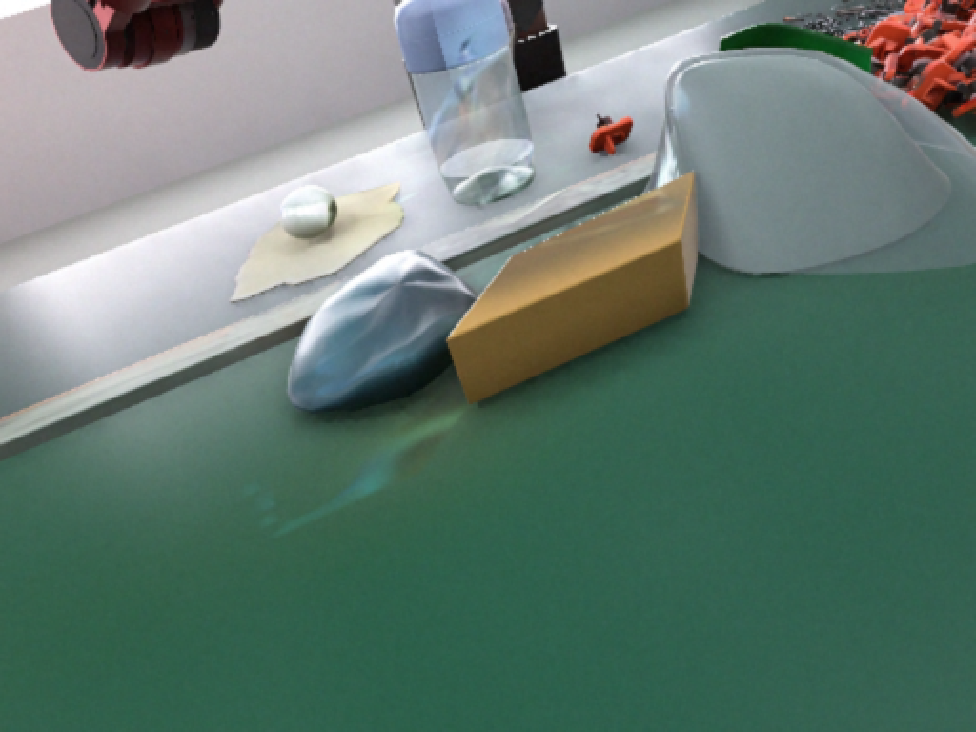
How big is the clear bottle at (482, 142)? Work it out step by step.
True size ≈ 10.1 cm
Opposite edges: (461, 65), (498, 200)
Size in pixels = √((498 − 461)² + (200 − 65)²) = 140 px
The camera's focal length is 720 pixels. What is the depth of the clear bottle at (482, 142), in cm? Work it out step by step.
Depth = focal length × true size ÷ size in pixels = 720 × 10.1 ÷ 140 = 51.9 cm
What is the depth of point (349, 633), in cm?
27.5
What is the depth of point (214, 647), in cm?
28.7
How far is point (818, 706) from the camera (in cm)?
21.0
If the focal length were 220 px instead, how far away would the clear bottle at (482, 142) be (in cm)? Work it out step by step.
Depth = focal length × true size ÷ size in pixels = 220 × 10.1 ÷ 140 = 15.9 cm
